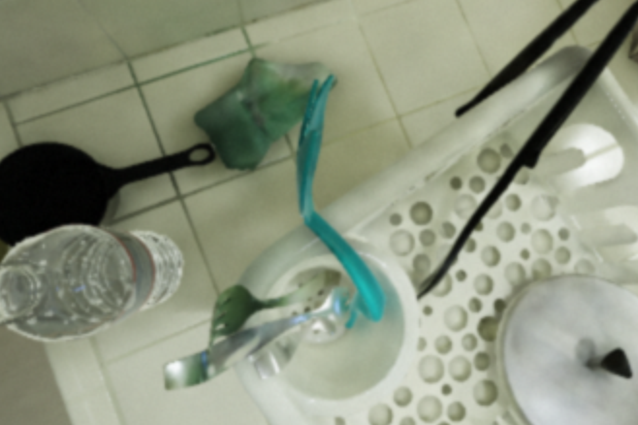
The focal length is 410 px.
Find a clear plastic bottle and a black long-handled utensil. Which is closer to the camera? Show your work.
Clear plastic bottle: pixel (43, 270), depth ~ 17.8 cm
Black long-handled utensil: pixel (518, 68), depth ~ 29.9 cm
Depths: 17.8 < 29.9
Closer to the camera: clear plastic bottle
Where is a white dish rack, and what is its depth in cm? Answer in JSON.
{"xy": [382, 356], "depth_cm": 28.8}
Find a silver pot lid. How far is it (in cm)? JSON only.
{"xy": [600, 375], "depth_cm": 33.5}
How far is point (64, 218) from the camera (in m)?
0.35
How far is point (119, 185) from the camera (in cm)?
32.5
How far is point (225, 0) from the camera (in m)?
0.35
